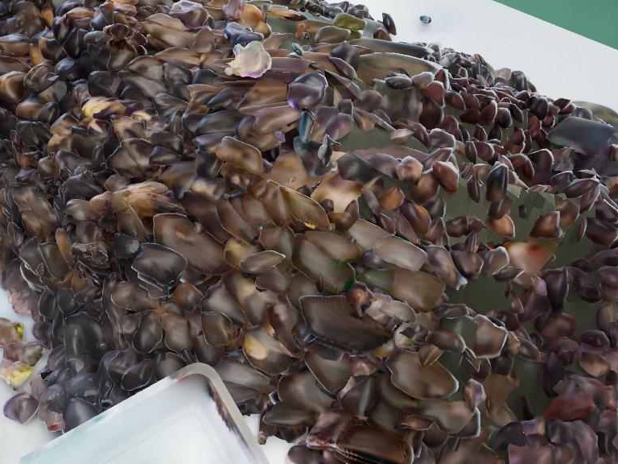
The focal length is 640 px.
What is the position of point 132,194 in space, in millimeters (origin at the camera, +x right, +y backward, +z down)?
(-174, -634, -37)

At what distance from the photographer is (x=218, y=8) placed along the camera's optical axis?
80.2cm

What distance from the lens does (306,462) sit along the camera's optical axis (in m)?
0.622

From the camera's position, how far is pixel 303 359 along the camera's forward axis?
650mm

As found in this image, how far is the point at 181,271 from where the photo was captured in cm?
63.1

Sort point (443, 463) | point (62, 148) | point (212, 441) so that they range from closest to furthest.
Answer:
point (212, 441)
point (443, 463)
point (62, 148)

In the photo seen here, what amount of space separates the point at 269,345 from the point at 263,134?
0.217m

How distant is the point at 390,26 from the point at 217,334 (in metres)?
0.684

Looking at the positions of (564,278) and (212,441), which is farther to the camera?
(564,278)

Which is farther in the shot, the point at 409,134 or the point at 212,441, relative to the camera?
the point at 409,134

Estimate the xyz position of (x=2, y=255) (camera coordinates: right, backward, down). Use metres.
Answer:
(-0.340, -0.716, 0.026)

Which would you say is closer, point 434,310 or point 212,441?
point 212,441

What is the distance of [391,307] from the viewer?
63.9cm

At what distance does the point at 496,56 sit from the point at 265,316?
0.698 metres

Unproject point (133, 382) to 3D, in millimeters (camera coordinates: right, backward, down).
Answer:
(-169, -620, 145)

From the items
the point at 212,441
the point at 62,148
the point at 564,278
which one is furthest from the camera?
the point at 564,278

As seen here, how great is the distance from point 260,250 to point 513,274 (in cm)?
26.7

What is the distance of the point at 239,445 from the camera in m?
0.511

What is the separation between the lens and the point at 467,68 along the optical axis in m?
1.001

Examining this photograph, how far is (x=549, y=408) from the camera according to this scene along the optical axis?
65.7 centimetres

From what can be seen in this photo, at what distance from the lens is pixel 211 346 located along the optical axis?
2.103ft

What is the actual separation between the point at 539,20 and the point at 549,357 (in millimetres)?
754

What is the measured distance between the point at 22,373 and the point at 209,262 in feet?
0.729
